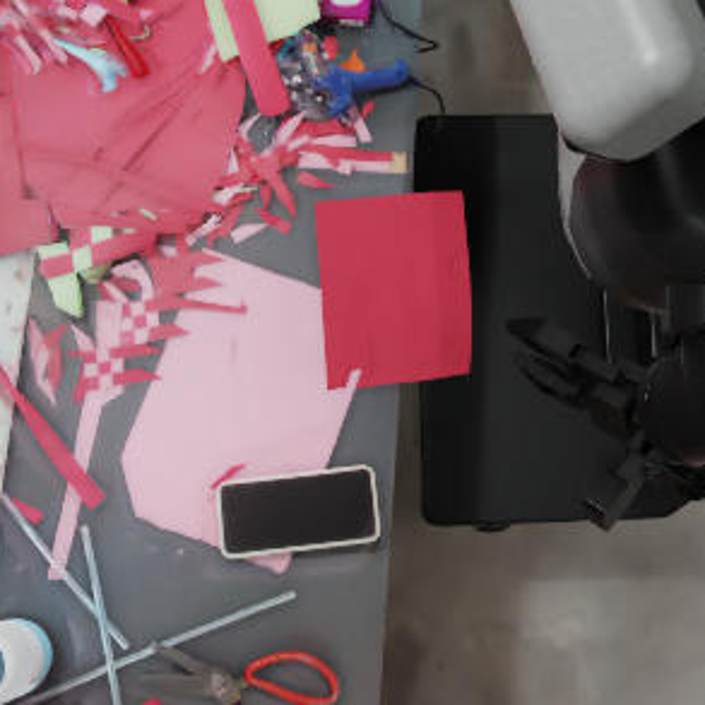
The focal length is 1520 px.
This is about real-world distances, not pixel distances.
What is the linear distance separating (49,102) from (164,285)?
24.2 cm

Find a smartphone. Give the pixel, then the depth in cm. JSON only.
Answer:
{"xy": [311, 511], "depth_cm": 164.4}

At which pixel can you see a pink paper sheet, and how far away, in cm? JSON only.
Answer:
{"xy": [208, 407], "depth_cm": 167.6}

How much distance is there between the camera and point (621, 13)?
0.939 m

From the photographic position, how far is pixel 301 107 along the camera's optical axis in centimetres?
172.2

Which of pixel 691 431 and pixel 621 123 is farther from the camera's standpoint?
pixel 691 431

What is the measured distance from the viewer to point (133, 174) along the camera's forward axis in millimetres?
1695

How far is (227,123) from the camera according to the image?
171.1 centimetres

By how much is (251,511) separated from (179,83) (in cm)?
48.4

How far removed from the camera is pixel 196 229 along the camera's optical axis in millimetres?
1694

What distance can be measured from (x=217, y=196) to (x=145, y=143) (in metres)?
0.100

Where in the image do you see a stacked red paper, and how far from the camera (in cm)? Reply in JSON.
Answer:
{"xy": [61, 92], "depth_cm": 170.8}

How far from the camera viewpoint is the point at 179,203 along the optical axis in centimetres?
169.4

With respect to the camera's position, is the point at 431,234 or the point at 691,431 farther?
the point at 431,234

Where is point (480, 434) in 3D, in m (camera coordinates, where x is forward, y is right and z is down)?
(2.096, 0.175, 0.112)

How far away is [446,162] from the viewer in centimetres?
214.7

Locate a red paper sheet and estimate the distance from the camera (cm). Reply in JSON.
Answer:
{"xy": [398, 314], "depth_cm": 169.0}

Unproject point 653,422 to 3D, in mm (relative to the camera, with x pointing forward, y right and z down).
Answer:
(1134, 225, 53)

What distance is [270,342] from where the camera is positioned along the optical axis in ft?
5.534

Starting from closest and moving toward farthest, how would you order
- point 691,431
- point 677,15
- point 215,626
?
1. point 677,15
2. point 691,431
3. point 215,626

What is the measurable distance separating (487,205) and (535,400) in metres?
0.283
